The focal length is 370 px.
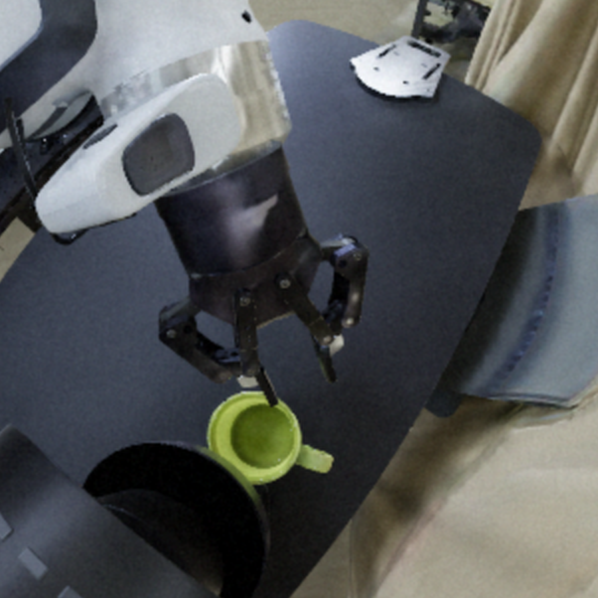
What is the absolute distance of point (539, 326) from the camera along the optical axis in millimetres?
559

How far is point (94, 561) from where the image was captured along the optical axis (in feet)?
0.210

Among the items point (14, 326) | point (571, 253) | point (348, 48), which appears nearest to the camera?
point (14, 326)

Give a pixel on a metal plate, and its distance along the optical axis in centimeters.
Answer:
[410, 60], 67.9 centimeters

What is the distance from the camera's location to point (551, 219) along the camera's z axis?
0.636m

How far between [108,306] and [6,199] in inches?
14.21

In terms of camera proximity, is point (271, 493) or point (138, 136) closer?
point (138, 136)

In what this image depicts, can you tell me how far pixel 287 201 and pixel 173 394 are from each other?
1.182 ft

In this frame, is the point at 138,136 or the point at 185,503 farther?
the point at 185,503

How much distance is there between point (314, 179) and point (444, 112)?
1.100 ft

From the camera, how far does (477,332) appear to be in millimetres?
679

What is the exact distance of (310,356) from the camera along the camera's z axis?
1.539 feet

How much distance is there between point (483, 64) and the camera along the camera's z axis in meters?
0.642

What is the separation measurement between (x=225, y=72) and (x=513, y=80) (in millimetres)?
792

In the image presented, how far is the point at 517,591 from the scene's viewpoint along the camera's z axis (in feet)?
0.617

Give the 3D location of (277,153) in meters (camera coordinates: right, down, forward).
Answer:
(-0.010, -0.070, 0.167)

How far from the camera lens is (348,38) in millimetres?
735

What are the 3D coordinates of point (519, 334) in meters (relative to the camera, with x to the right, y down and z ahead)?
(0.403, 0.061, 0.585)
